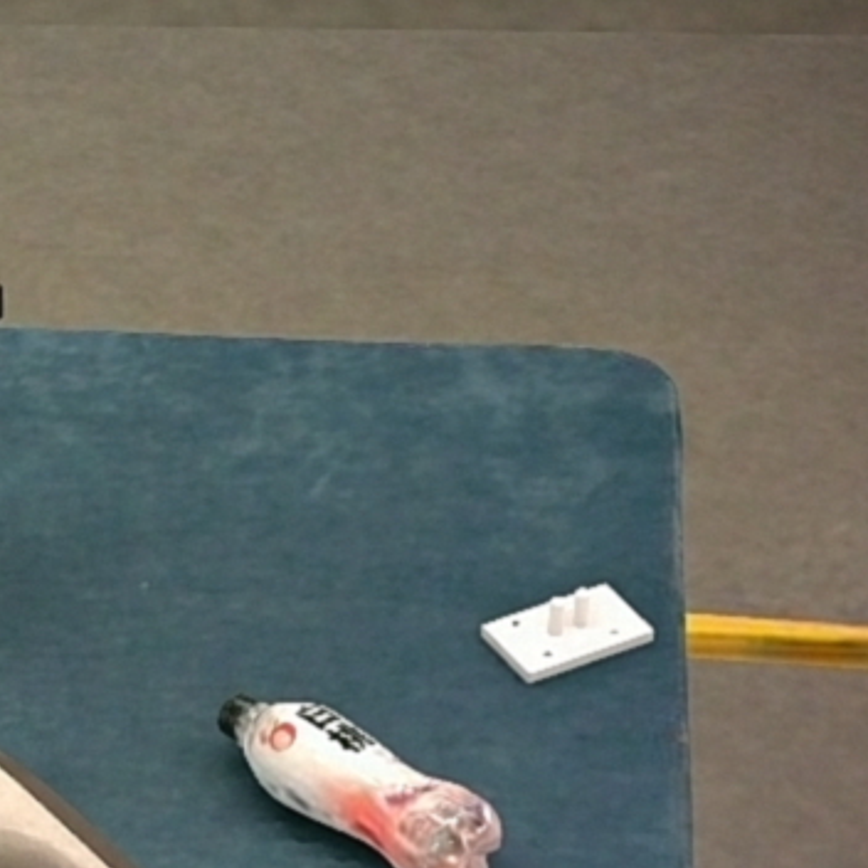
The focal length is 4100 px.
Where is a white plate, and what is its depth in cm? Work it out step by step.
Location: (588, 612)
Opposite edges: (554, 596), (578, 665)
Size in the image = √((578 - 554)² + (665 - 596)²) = 73 px
Actual size ≈ 4.9 cm
Distance from the camera = focal length × actual size / size in the image = 4100 × 4.9 / 73 = 275.2 cm
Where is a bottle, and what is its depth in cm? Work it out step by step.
Location: (341, 777)
Opposite edges: (242, 720), (485, 862)
Size in the image = √((485 - 242)² + (862 - 720)²) = 281 px
Actual size ≈ 19.0 cm
Distance from the camera = focal length × actual size / size in the image = 4100 × 19.0 / 281 = 277.2 cm
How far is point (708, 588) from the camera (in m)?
4.077
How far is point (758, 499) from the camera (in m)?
4.192
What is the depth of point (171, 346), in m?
3.079
